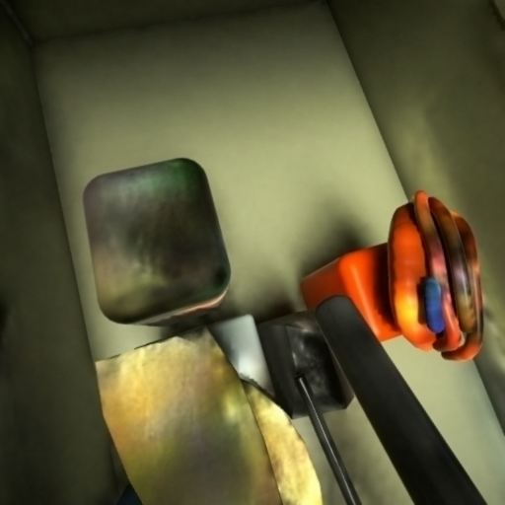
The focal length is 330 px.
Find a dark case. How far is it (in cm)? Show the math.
Position in the image: (133, 224)
Opposite edges: (90, 259), (220, 231)
Span in pixels = sqrt((220 - 90)**2 + (259 - 231)**2) = 133 px
Actual span ~ 6.2 cm
Distance = focal length * actual span / span in pixels = 330 * 6.2 / 133 = 15.4 cm
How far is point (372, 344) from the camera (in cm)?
11.3
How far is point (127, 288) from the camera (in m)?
0.145
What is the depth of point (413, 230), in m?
0.164
